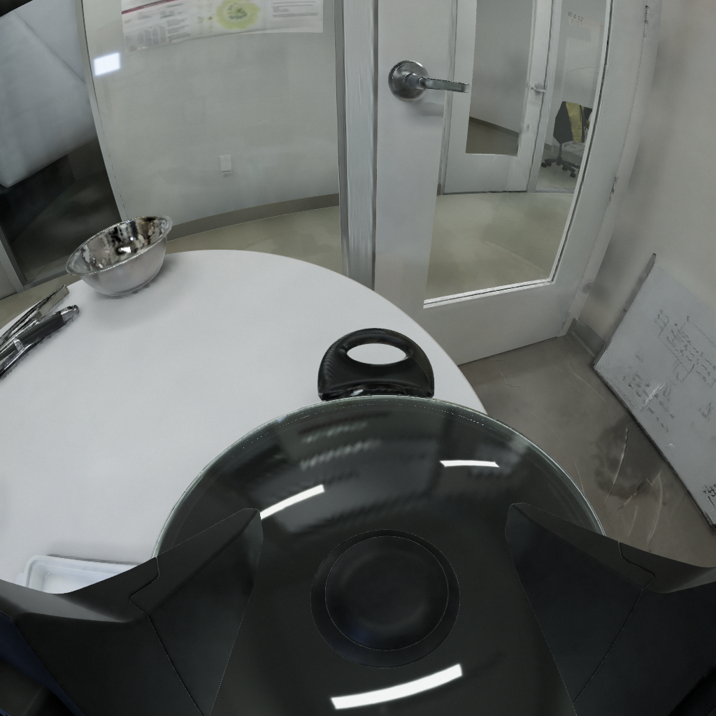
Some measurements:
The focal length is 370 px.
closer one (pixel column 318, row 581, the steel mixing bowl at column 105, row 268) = Pixel column 318, row 581.
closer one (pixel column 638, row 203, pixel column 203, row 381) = Pixel column 203, row 381.
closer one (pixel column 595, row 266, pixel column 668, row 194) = Pixel column 668, row 194.
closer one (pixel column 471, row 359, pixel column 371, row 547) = Pixel column 371, row 547.
